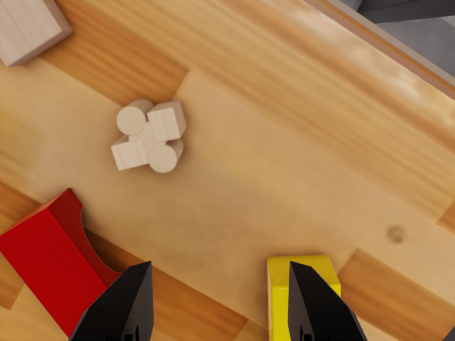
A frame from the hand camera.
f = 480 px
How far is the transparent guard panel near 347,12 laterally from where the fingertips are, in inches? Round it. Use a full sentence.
The lateral move that lines the hand up with the transparent guard panel near 347,12 is 2 inches to the right.
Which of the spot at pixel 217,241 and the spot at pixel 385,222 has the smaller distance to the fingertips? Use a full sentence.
Measured against the spot at pixel 217,241 and the spot at pixel 385,222, the gripper tips sit closer to the spot at pixel 217,241.
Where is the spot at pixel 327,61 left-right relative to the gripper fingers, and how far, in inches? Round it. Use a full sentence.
The side-to-side move that centers the gripper on the spot at pixel 327,61 is 2 inches to the right.
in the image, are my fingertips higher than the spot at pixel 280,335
Yes.
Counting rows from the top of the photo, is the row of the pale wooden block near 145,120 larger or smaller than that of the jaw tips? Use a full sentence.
The row number is smaller for the pale wooden block near 145,120.
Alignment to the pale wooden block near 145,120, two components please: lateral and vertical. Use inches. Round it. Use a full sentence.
To center the pale wooden block near 145,120 on the tool axis, the gripper moves 1 inch to the left and 2 inches up.
